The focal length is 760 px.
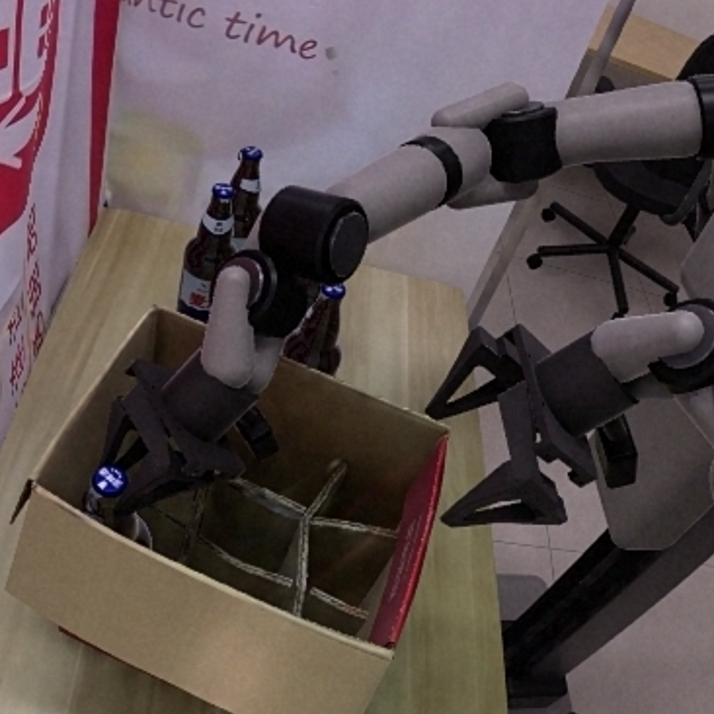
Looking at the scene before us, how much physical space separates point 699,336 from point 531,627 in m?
0.991

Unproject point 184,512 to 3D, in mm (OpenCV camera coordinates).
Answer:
(-174, 158, 751)

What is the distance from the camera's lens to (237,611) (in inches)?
19.62

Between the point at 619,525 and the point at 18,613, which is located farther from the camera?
the point at 619,525

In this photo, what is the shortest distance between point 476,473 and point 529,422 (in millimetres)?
546

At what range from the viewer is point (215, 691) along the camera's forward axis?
508 mm

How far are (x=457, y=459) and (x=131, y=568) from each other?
0.571 metres

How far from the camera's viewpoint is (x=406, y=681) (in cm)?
76.2

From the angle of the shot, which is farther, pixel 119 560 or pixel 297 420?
pixel 297 420

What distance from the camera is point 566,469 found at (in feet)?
6.752

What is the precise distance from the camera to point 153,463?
20.52 inches

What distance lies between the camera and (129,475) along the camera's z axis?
2.510 feet

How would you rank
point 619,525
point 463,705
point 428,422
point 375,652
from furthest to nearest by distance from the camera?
point 619,525
point 463,705
point 428,422
point 375,652

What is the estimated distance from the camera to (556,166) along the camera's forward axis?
698 millimetres

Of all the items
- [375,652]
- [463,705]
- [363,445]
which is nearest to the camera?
[375,652]

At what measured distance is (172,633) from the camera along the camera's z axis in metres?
0.507

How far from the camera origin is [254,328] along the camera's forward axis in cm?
53.4

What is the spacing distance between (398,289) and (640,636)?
115.6 centimetres

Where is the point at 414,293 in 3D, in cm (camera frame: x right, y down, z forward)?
(9.1, -10.0, 120.7)

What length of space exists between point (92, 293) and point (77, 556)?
0.587 meters

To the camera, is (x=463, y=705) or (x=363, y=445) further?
(x=463, y=705)

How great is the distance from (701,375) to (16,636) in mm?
656

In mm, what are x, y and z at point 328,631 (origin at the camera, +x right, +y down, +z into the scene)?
(-19, 186, 497)
